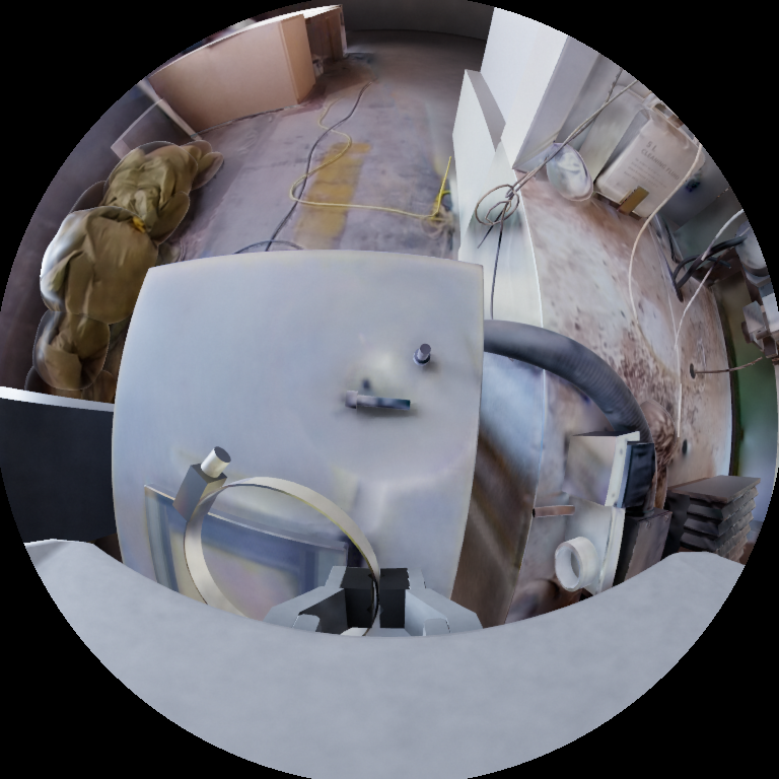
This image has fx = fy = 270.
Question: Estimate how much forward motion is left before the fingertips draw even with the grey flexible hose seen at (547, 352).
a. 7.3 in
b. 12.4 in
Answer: a.

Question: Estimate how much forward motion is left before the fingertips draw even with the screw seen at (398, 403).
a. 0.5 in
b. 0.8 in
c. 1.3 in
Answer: c.

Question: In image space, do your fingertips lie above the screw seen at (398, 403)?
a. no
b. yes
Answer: a.

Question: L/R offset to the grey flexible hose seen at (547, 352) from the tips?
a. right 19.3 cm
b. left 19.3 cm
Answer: a.

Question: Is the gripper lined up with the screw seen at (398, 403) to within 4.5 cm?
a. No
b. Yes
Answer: a.

